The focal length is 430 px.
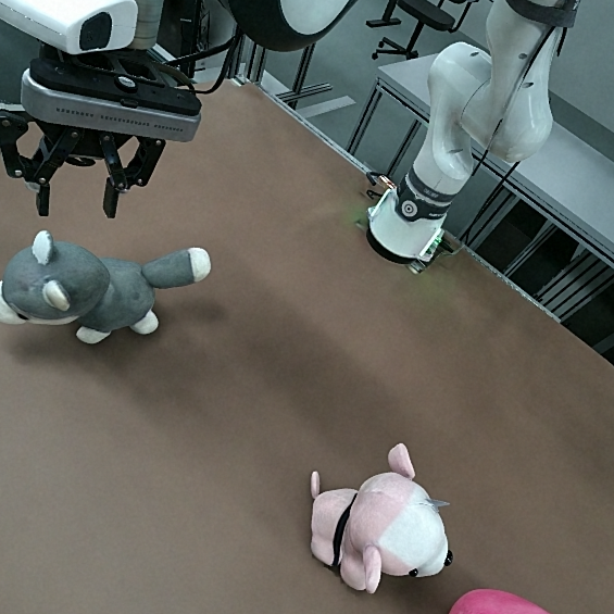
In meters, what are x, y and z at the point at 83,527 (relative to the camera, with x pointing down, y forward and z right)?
(0.255, 0.508, -0.259)

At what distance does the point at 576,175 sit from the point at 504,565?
159.8 centimetres

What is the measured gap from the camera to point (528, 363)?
0.92 metres

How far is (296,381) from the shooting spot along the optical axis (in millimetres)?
714

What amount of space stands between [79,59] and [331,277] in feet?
2.03

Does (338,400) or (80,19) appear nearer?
(80,19)

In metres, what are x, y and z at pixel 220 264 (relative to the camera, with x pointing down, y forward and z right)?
(-0.079, 0.817, -0.162)

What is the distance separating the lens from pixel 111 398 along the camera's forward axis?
606 millimetres

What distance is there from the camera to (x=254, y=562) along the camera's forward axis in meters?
0.54

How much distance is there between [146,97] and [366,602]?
611 mm

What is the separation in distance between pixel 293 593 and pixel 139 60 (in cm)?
59.0

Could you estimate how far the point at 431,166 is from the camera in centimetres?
82.3

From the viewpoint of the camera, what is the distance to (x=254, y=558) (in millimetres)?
541

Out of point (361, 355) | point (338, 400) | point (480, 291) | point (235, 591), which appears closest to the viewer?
point (235, 591)

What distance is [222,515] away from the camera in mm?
559

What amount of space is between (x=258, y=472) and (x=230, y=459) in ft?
0.14

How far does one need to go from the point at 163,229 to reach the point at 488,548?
0.77 m

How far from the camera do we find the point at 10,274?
515 mm

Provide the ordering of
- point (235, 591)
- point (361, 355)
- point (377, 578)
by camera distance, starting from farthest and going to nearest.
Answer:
point (361, 355) > point (235, 591) > point (377, 578)

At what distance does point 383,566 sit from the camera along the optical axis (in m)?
0.46

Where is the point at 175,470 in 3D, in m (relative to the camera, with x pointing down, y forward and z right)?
(0.215, 0.576, -0.173)

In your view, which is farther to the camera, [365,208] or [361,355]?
[365,208]

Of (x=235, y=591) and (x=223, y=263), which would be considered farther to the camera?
(x=223, y=263)
